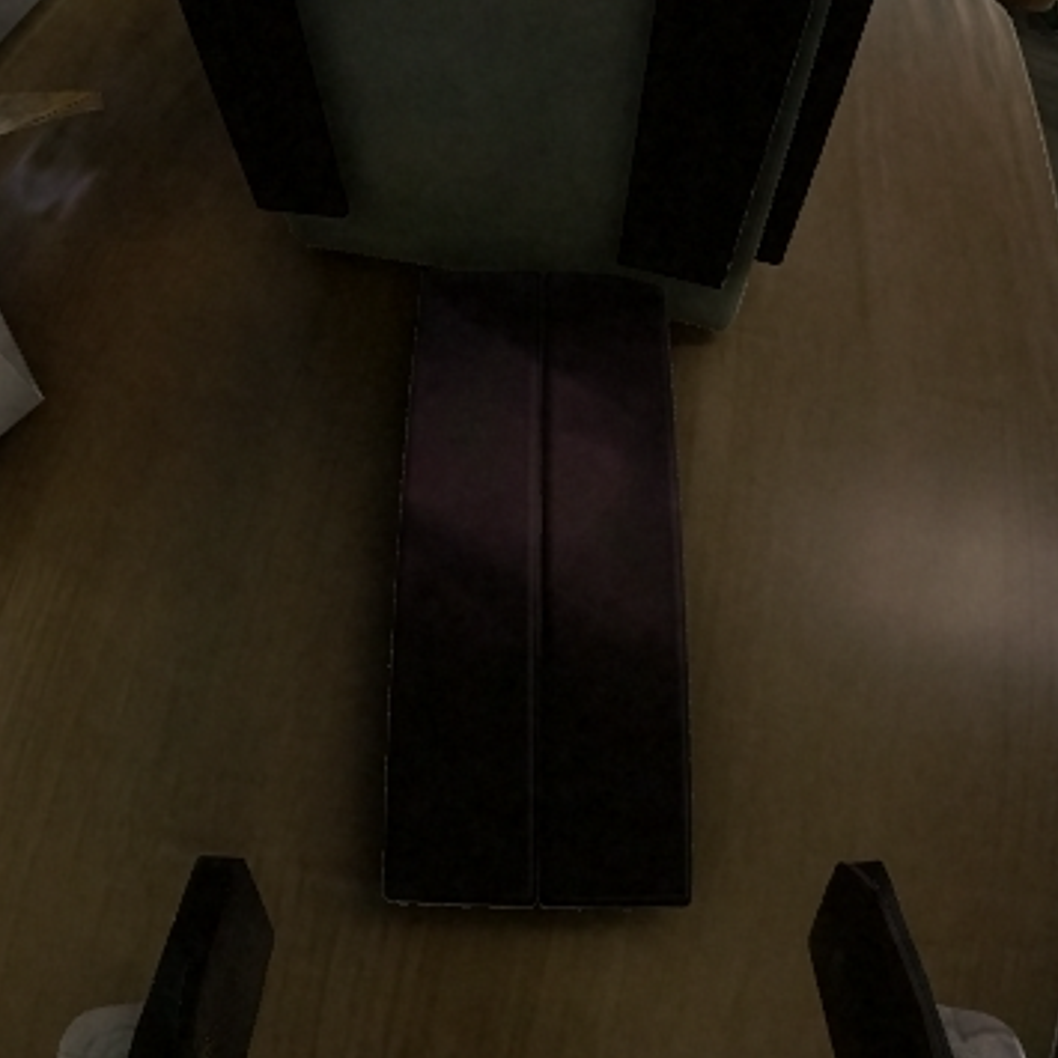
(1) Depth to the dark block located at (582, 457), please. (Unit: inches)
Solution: Approx. 7.5in
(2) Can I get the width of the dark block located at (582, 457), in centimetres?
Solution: Approx. 6.4cm
